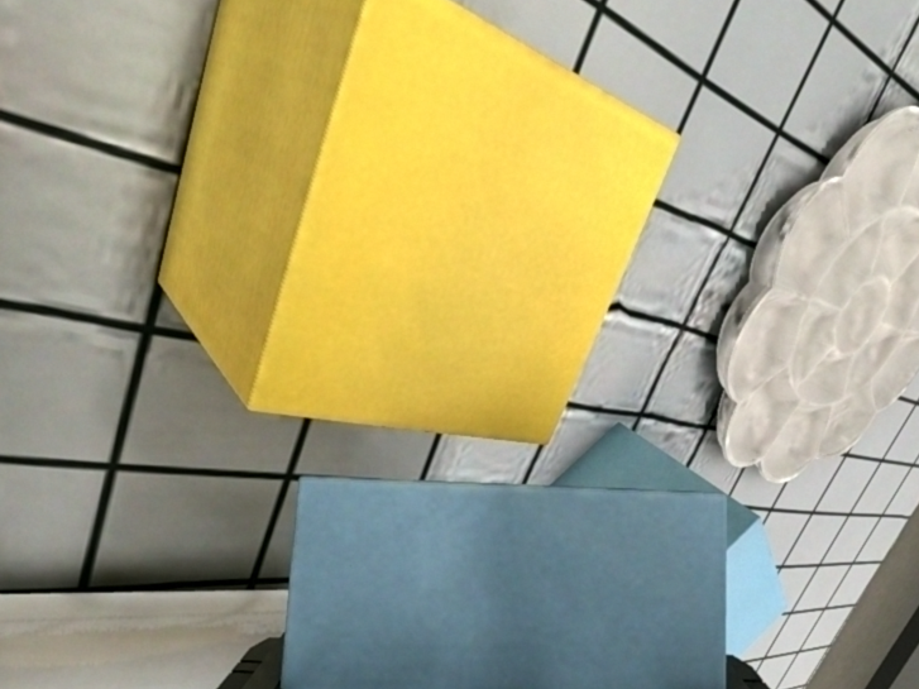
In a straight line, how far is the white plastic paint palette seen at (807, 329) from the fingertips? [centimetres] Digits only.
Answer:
24.1
